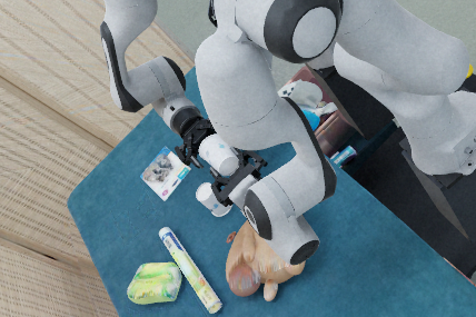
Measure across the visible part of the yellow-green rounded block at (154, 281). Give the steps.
Physical size ≈ 10.1 cm
Edge pixels: (154, 263), (154, 302)
Size in the image = 302 - 263 = 39 px
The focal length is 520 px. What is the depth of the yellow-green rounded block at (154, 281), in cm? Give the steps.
Depth = focal length * physical size / size in the image = 520 * 10.1 / 39 = 134.7 cm
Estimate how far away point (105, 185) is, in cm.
173.6
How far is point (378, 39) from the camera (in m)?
0.797
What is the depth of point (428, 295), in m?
1.057
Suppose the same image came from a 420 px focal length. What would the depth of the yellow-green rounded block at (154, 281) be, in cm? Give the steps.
Depth = focal length * physical size / size in the image = 420 * 10.1 / 39 = 108.8 cm
